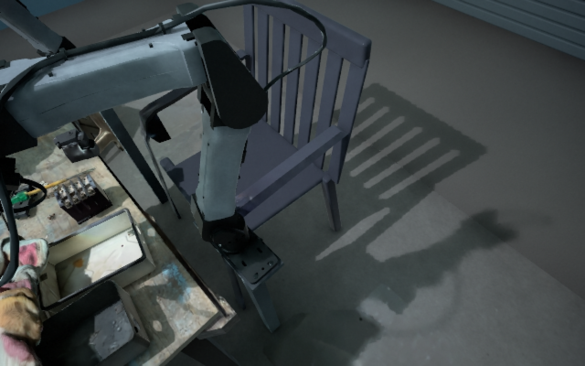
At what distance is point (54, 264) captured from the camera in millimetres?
682

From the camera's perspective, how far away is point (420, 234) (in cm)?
142.3

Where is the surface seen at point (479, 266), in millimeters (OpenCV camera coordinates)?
(743, 333, 1325)

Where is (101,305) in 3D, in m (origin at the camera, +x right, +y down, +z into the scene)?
(-0.355, 0.226, 0.617)

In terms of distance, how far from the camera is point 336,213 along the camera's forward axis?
1318mm

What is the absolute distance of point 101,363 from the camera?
0.52 meters

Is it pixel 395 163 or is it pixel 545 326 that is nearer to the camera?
pixel 545 326

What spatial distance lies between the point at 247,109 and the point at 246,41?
84.4 centimetres

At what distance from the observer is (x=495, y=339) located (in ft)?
3.83

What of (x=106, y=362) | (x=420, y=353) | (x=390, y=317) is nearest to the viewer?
(x=106, y=362)

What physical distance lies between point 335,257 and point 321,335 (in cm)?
30.8

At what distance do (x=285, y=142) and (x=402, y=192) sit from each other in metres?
0.67

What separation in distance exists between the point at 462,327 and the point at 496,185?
70.3cm

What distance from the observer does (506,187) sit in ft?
5.05

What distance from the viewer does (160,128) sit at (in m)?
1.12

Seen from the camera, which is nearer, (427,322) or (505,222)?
(427,322)

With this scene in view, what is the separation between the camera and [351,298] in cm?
128.1

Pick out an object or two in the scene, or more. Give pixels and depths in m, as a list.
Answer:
- dark terminal block [80, 205]: 0.720 m
